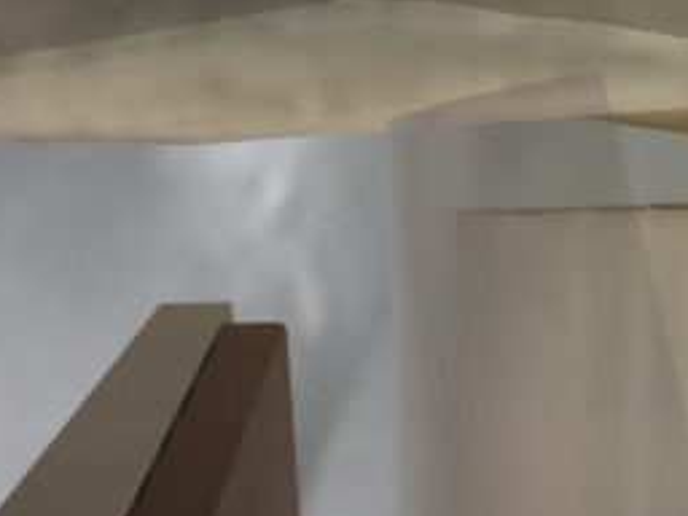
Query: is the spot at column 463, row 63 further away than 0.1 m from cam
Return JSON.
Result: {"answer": false}
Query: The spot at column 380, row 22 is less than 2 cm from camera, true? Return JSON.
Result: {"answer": false}
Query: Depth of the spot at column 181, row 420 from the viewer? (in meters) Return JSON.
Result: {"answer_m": 0.069}
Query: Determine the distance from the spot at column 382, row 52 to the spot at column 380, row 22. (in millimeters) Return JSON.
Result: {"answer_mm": 9}
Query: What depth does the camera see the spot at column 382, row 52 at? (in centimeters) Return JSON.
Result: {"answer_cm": 6.6}
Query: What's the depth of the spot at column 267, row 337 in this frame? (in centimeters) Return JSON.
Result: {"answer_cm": 7.9}
